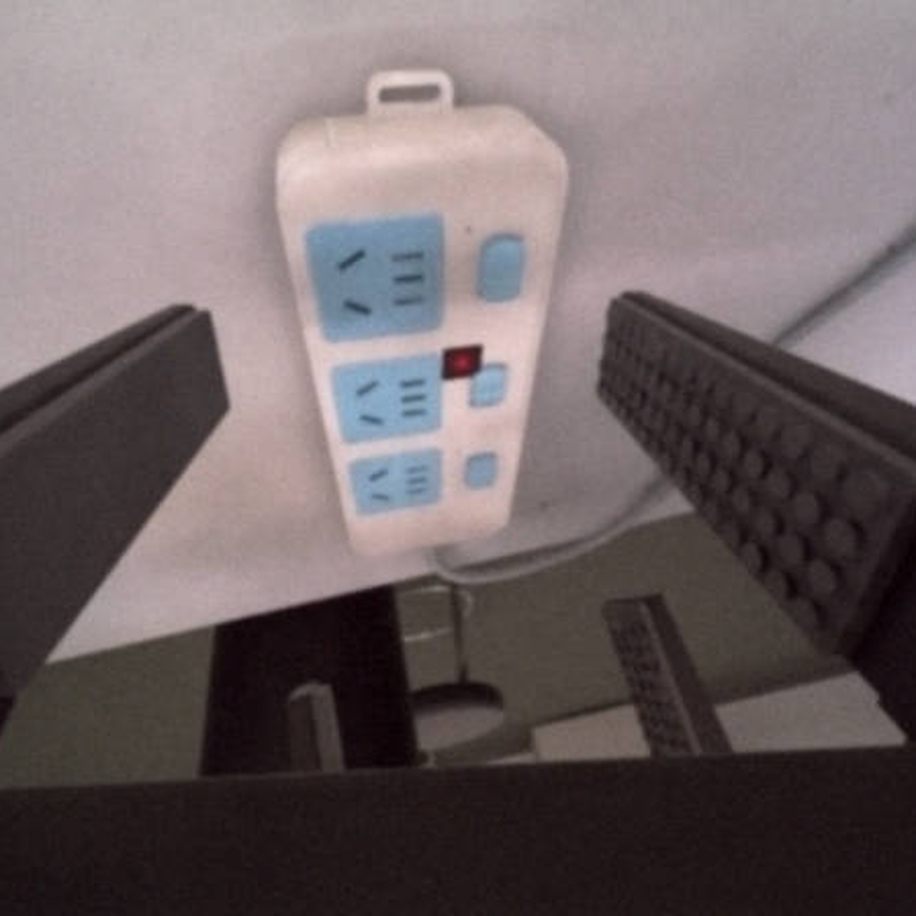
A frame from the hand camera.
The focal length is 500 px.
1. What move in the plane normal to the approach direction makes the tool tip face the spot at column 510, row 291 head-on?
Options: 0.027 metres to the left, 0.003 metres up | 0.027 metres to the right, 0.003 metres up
0.027 metres to the right, 0.003 metres up
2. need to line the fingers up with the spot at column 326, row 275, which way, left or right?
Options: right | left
left
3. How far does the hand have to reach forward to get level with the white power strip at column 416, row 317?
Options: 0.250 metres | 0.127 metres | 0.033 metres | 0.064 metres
0.033 metres
